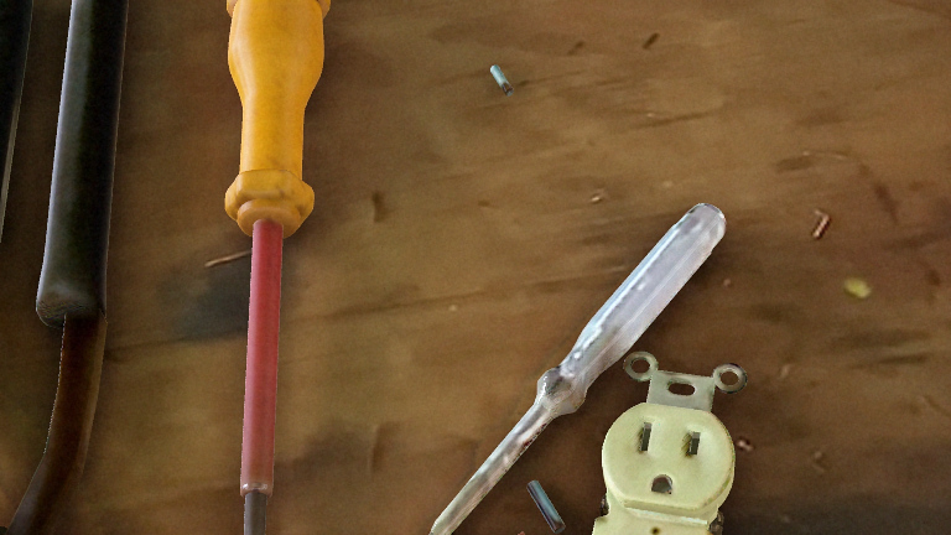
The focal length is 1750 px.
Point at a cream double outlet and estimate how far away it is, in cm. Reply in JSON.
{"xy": [675, 446], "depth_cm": 45.4}
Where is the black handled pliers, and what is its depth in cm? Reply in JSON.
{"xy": [78, 284], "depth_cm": 49.8}
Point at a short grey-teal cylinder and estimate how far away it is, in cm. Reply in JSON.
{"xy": [551, 519], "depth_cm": 46.0}
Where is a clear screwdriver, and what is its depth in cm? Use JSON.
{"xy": [679, 240], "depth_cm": 49.5}
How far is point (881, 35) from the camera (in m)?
0.548
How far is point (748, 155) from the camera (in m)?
0.526
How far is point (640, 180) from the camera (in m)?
0.524
